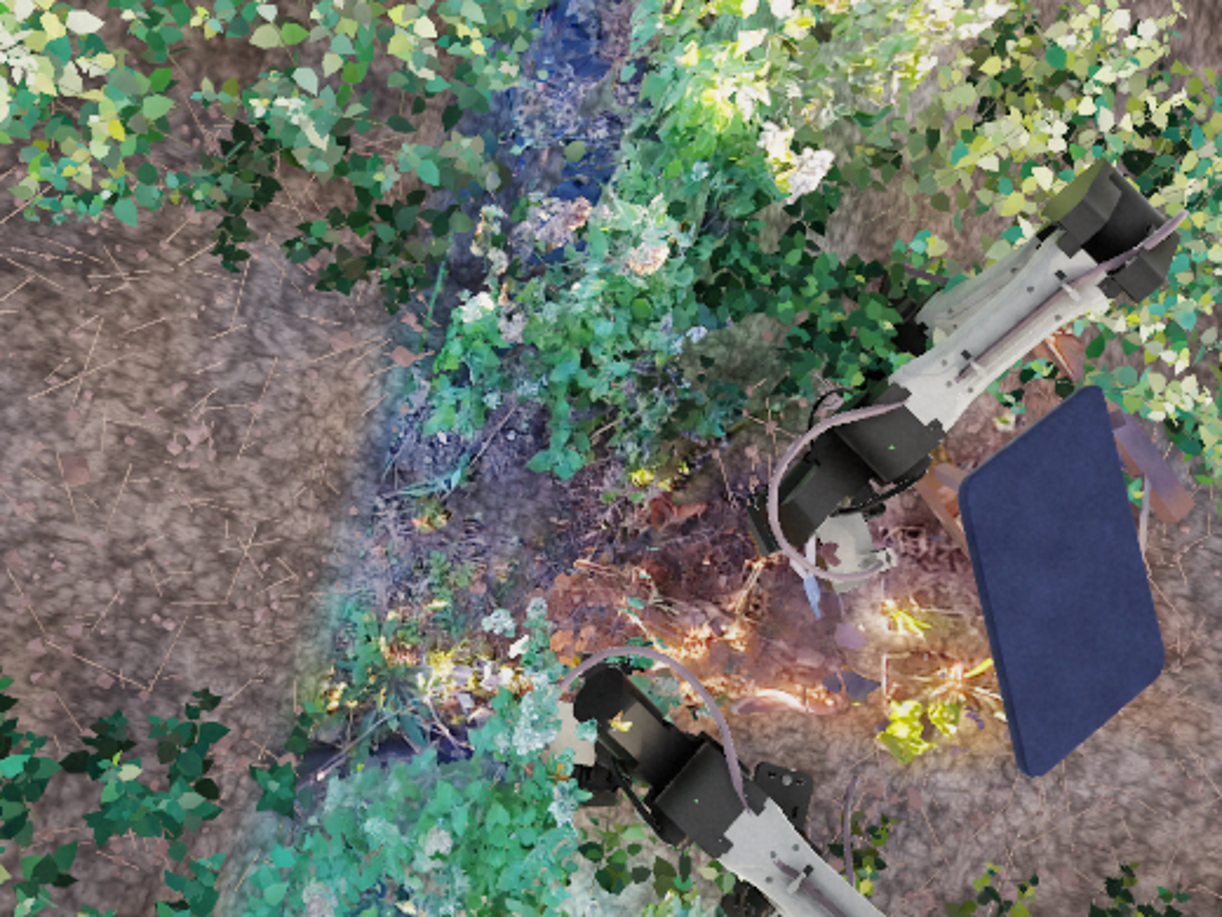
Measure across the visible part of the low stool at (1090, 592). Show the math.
Real size ≈ 28.3 cm
Edges: (1029, 425), (1130, 701)
Size in pixels = √((1130 - 1029)² + (701 - 425)²) = 294 px
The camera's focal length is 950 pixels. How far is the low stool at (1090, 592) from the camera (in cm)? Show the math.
Distance from the camera = focal length × real size / size in pixels = 950 × 28.3 / 294 = 91.4 cm
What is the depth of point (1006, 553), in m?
0.911
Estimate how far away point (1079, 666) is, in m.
0.911
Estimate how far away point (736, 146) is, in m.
0.956
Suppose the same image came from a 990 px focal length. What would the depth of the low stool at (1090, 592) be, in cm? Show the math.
Distance from the camera = focal length × real size / size in pixels = 990 × 28.3 / 294 = 95.3 cm
